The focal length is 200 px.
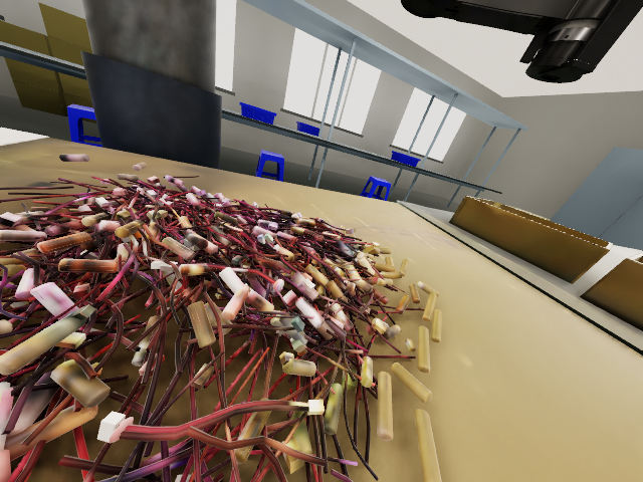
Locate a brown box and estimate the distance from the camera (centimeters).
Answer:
(567, 253), 24.4 centimeters

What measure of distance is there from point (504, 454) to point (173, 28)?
17.13 inches

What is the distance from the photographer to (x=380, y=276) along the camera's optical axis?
0.343ft

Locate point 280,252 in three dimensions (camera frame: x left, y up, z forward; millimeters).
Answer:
(18, -5, 87)

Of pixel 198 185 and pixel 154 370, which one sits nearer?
pixel 154 370

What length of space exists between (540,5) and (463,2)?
4.09 inches

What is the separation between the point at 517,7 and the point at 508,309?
45.9 centimetres

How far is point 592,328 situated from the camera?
6.64 inches

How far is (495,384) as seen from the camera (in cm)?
9.6

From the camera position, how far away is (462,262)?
0.219 metres

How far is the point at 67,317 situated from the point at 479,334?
0.180m

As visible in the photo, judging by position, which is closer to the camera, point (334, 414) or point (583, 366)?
point (334, 414)

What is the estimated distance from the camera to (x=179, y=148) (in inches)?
11.26

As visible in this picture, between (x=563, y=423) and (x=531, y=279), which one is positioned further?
(x=531, y=279)

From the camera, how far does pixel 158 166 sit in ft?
0.738

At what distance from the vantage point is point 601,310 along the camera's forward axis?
0.646 ft

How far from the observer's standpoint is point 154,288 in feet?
0.198

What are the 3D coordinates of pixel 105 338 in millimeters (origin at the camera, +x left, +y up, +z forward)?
(75, -34, 70)
